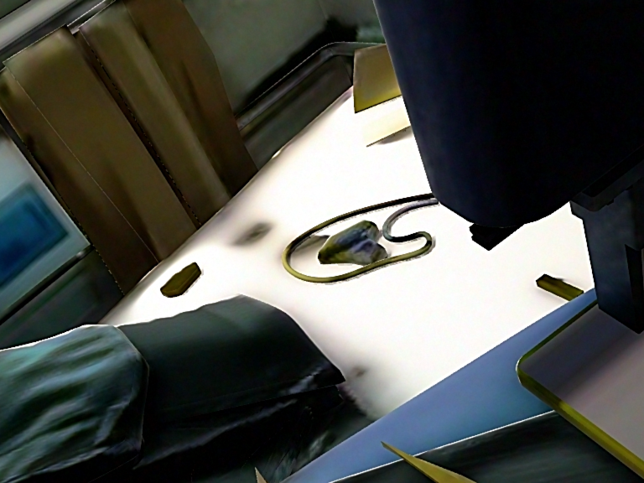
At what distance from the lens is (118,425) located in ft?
1.722

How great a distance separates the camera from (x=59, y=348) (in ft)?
1.975

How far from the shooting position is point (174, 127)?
107.8 cm

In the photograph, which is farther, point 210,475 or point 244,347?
point 244,347

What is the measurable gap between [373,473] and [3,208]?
2.299 ft

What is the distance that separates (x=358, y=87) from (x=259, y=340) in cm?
39.4

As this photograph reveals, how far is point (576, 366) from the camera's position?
354mm

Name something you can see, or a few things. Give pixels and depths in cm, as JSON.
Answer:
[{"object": "olive rectangular block", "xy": [558, 284], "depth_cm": 59.7}, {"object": "thin curved cable", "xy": [302, 236], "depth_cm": 76.5}]

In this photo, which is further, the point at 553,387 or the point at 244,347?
the point at 244,347

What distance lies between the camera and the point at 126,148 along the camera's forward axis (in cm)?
101.7

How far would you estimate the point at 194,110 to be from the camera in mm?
1107

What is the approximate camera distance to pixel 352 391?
603 millimetres

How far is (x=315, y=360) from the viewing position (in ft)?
1.918

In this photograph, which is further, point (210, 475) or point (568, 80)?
point (210, 475)

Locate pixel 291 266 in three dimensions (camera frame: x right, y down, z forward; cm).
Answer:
(-2.6, 2.1, 74.5)

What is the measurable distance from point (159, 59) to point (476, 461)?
817 millimetres

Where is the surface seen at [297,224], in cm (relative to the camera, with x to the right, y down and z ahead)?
(-2.2, -1.5, 79.2)

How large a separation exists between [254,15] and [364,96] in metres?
0.347
